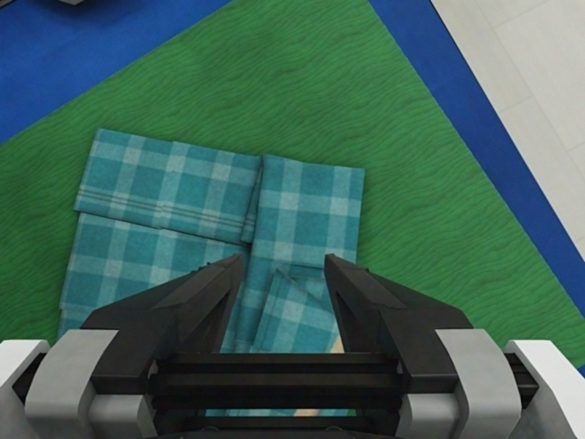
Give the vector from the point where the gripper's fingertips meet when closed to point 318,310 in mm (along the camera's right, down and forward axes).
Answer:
(24, 50, 72)

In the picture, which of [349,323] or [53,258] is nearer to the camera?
[349,323]

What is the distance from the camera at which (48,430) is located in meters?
0.067

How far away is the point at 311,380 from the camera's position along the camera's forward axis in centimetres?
7.7

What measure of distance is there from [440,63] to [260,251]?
0.992 ft

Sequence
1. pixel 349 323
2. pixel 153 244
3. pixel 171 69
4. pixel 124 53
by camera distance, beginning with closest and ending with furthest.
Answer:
pixel 349 323 → pixel 153 244 → pixel 171 69 → pixel 124 53

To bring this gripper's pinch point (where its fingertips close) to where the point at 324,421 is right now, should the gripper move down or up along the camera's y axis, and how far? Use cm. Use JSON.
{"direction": "down", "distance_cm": 4.4}

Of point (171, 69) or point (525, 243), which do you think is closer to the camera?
point (525, 243)

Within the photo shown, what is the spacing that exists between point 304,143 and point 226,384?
8.68 inches

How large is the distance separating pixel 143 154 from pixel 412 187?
0.231 m

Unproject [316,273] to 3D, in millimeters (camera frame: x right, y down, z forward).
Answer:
(19, 42, 244)

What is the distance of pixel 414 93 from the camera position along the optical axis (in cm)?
26.5

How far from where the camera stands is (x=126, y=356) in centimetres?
7.3

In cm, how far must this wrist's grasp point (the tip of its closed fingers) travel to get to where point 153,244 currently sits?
14.7

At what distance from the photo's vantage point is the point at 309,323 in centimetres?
23.2

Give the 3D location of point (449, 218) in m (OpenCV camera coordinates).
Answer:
(0.130, -0.001, 0.256)

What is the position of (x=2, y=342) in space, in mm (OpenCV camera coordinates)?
(-78, 33, 84)

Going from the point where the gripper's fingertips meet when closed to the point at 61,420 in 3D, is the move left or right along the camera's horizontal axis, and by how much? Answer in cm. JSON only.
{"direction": "left", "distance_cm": 4.4}

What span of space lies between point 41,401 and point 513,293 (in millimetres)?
296

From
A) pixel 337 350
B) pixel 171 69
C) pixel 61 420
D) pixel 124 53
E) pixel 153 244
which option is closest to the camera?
pixel 61 420

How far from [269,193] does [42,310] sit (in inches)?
8.88

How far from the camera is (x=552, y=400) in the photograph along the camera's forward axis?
0.239 ft

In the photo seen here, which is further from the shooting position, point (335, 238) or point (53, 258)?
point (53, 258)

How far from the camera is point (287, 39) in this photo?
0.902ft

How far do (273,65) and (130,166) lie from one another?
153mm

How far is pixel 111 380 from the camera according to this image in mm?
68

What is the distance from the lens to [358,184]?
0.806ft
